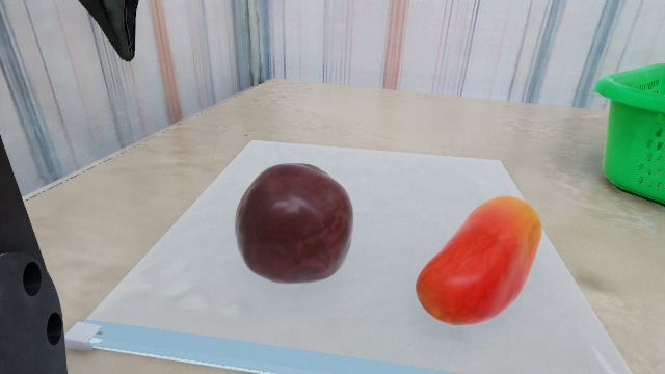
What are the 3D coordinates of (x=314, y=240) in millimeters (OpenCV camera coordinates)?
(-10, 29, 207)

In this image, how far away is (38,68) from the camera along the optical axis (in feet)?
1.320

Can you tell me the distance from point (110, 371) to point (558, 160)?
0.470 meters

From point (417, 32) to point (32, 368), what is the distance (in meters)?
0.759

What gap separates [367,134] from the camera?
0.503m

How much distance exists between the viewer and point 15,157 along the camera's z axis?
392 millimetres

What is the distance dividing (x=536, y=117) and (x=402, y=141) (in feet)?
0.853

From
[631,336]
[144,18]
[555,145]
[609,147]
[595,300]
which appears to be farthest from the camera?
[144,18]

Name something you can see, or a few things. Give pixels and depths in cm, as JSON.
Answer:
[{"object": "dark brown round fruit", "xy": [298, 235], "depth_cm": 20.4}]

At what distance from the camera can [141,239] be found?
11.22 inches

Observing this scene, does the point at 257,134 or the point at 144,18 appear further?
the point at 144,18

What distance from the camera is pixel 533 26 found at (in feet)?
2.187

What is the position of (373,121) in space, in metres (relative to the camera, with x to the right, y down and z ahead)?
(0.060, -0.096, 0.554)

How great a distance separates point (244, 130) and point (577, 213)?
0.385m

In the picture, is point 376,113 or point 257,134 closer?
point 257,134

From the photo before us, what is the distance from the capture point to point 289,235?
203 millimetres

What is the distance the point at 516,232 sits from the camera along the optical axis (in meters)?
0.220

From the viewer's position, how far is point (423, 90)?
2.505 feet
